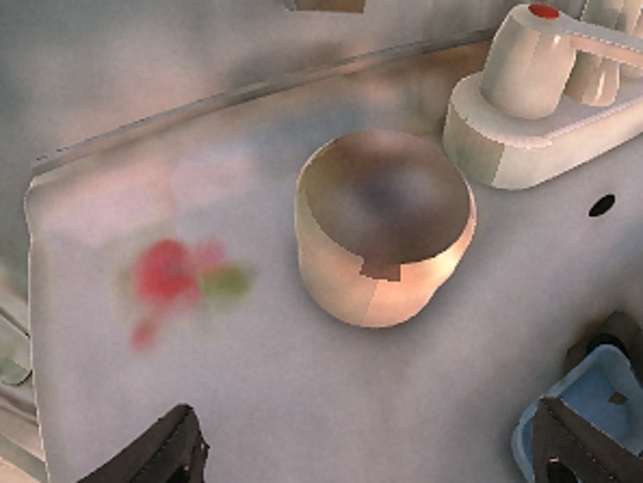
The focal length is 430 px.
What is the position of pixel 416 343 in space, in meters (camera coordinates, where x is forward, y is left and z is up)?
(0.161, -0.036, -0.039)

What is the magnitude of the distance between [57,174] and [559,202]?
0.249m

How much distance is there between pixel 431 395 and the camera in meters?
0.172

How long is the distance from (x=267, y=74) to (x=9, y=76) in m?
0.122

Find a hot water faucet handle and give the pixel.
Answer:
[527, 81]

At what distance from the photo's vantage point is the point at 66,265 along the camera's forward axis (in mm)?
164

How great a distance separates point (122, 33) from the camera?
151mm

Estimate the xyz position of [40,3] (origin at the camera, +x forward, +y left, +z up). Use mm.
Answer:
(125, 111, 86)

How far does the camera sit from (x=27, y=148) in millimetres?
170

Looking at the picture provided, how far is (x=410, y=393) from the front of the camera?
15.8 cm

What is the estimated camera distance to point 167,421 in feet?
0.287

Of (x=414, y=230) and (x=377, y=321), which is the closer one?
(x=414, y=230)

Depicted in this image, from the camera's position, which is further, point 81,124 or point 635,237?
point 635,237

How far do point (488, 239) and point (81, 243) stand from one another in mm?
183

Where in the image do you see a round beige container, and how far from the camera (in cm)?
(401,217), 13.3 cm

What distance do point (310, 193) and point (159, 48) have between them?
96 mm

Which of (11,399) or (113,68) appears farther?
(11,399)

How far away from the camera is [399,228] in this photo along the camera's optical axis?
13.1 centimetres

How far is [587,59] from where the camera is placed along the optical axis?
17.0cm
